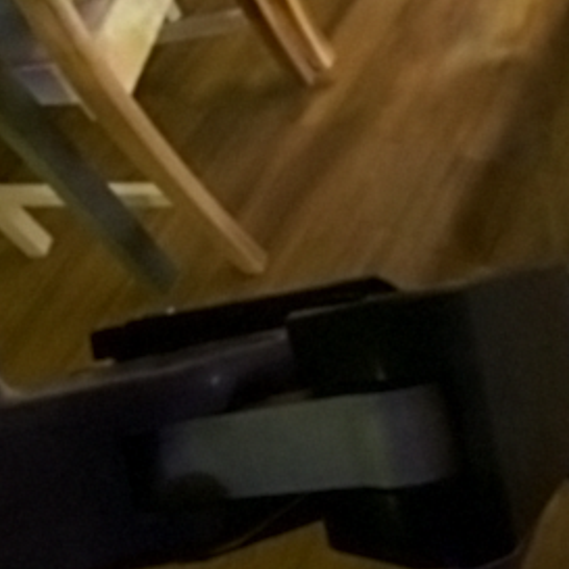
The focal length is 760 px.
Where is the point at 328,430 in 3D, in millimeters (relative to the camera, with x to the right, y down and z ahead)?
(5, 15, 77)

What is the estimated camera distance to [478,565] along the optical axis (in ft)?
0.228

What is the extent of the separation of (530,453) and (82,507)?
4.7 cm

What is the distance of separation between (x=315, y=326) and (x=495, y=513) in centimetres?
2.6

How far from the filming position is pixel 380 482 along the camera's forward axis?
2.89 inches

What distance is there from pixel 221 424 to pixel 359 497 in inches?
0.67

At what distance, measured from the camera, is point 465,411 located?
0.070 m

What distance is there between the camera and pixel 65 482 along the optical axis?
0.270ft

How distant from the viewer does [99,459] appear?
0.083 m

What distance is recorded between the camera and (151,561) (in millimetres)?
84

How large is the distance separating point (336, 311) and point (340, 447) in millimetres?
14

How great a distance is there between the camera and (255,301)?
0.113 meters

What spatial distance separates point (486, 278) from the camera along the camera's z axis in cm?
8.0

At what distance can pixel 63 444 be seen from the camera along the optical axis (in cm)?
8.2

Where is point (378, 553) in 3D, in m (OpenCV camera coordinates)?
(0.010, 0.027, 0.076)

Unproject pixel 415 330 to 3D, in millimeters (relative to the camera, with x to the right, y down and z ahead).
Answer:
(13, 4, 70)
